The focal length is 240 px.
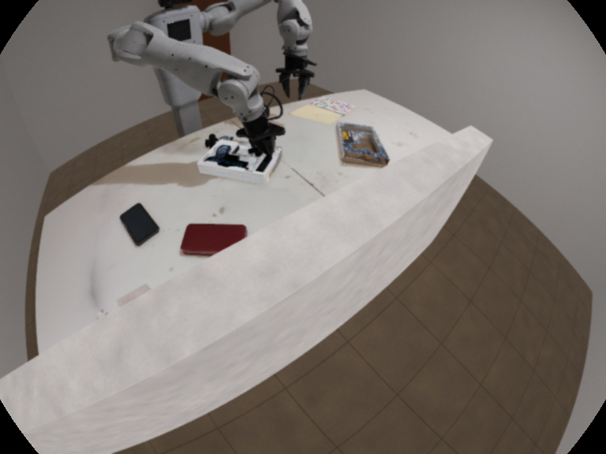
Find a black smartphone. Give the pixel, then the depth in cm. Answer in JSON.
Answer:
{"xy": [144, 227], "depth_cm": 53.9}

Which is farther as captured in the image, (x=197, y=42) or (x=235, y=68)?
(x=197, y=42)

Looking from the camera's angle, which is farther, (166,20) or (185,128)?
(185,128)

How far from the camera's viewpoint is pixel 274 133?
60.7 cm

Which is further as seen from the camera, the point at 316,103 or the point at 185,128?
the point at 316,103

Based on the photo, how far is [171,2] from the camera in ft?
1.506

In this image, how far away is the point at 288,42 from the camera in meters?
0.611

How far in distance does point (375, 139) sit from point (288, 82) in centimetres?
38.9

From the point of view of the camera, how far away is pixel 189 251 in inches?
19.46

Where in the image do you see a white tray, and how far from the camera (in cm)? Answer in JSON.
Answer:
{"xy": [238, 171], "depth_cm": 65.7}

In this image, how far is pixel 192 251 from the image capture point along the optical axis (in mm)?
495

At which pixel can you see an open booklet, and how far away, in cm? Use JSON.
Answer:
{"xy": [334, 106], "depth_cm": 106.0}

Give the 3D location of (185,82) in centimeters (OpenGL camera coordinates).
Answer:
(-28.2, 34.7, -45.5)

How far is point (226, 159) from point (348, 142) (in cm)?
41.4

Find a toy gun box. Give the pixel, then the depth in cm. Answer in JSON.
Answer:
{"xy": [362, 152], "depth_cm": 75.3}

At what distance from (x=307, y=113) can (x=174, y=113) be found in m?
0.595

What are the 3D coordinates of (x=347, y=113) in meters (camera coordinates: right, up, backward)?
(0.210, 0.536, -1.030)

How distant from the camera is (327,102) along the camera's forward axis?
1.091 metres

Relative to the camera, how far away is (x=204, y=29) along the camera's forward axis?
0.656 metres

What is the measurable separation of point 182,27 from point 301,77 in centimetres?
49.2

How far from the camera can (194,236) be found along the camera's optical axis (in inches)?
20.41
